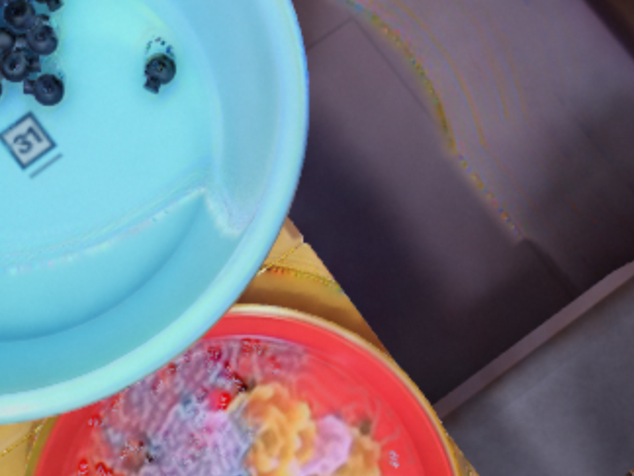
Q1. Which one is more distant from the lens: pixel x=179, y=114 or pixel x=576, y=353?
A1. pixel x=576, y=353

Q2. Find the distance between pixel x=253, y=59 and the camera. Give it in millimeters. Digits only.
A2. 576

Q3. In this picture, how far from the camera is pixel x=83, y=18 in millimeters? Digits only.
A3. 641

Q4. Between pixel x=623, y=341 and pixel x=339, y=457, which is at greater depth?
A4. pixel x=623, y=341

Q5. Pixel x=290, y=357 is how far from the camera in millimeters? Digits only.
A5. 614

